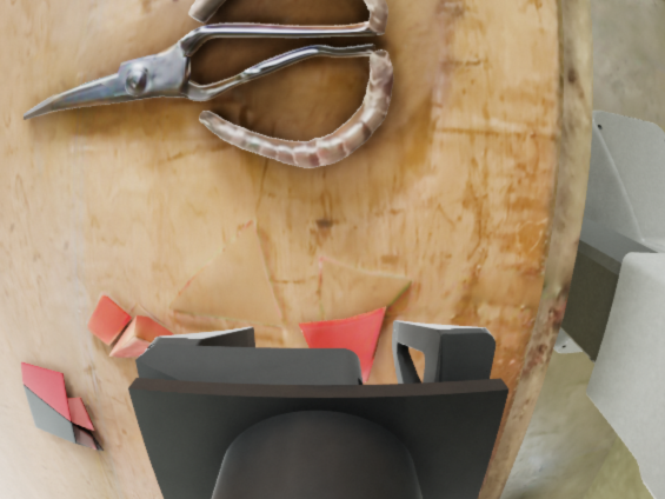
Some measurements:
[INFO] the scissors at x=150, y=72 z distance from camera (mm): 194
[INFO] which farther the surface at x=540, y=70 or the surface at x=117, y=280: surface at x=117, y=280
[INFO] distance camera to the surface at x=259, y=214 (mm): 228
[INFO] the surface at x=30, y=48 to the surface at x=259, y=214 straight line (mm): 200
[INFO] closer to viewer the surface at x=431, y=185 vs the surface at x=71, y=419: surface at x=431, y=185
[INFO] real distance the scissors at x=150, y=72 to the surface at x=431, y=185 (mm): 172
